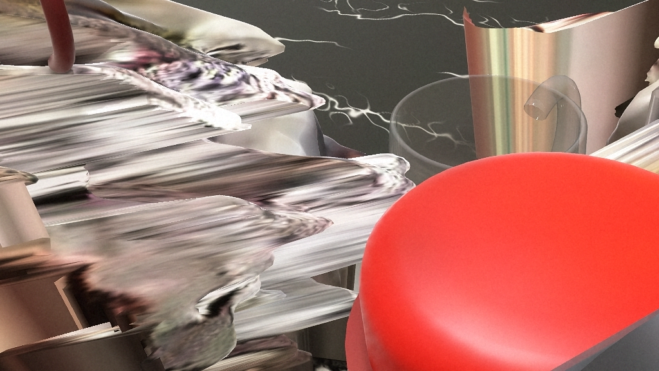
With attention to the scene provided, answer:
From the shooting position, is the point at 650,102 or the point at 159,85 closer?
the point at 159,85

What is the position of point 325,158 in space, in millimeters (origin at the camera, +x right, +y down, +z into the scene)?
(-1, -9, 264)

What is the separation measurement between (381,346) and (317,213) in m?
0.09

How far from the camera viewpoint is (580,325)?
168mm

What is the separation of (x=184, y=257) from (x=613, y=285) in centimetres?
14.2

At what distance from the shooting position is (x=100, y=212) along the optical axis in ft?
0.91

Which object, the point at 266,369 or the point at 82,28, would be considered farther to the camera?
the point at 266,369

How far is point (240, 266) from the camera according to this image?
0.26 m

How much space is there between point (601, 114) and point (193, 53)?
274mm

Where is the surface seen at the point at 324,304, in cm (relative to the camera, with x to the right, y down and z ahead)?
(-0.2, 4.6, 29.7)

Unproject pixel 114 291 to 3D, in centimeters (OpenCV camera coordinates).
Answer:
(-7.5, 3.7, 26.5)

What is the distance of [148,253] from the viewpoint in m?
0.26

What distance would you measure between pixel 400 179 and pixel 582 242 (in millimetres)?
77

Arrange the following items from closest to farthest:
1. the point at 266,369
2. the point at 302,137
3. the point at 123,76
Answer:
the point at 123,76 → the point at 302,137 → the point at 266,369

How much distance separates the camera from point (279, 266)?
0.31 meters

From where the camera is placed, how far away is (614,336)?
76 millimetres

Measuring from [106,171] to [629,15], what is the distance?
0.932 ft

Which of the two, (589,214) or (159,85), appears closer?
(589,214)

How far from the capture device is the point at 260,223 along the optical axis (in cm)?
24.9

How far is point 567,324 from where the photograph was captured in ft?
0.55

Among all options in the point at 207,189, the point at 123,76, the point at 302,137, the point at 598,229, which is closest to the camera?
the point at 598,229

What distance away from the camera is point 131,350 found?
0.898 feet
